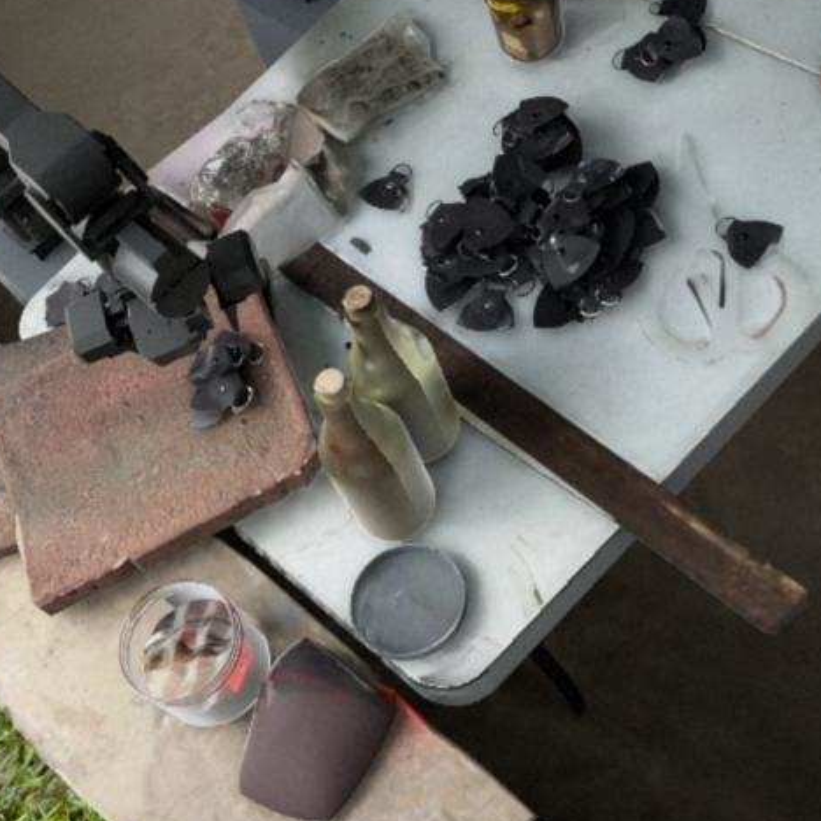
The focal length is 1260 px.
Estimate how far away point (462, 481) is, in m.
1.199
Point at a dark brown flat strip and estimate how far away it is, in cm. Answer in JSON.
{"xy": [667, 528], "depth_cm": 111.4}
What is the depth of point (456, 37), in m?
1.455
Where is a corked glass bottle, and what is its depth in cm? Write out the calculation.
Position in the image: (362, 432)
Edges: (331, 479), (410, 440)
Size in the image = √((410 - 331)² + (479 - 440)²) = 88 px
Physical size ≈ 7.6 cm
Distance from the camera = focal length × physical size / size in the image = 1260 × 7.6 / 88 = 108.8 cm
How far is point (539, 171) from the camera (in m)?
1.271
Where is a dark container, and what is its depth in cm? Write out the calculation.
Position in the image: (307, 700)
Edges: (266, 806), (350, 666)
Size in the image = √((350 - 266)² + (806 - 666)²) = 163 px
Physical size ≈ 14.1 cm
Distance from the camera = focal length × physical size / size in the image = 1260 × 14.1 / 163 = 109.0 cm
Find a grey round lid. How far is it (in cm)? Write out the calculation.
Position in the image: (411, 627)
Edges: (357, 636), (457, 569)
Size in the image = √((457 - 357)² + (636 - 569)²) = 120 px
Physical size ≈ 11.0 cm
Distance from the camera = focal length × physical size / size in the image = 1260 × 11.0 / 120 = 115.5 cm
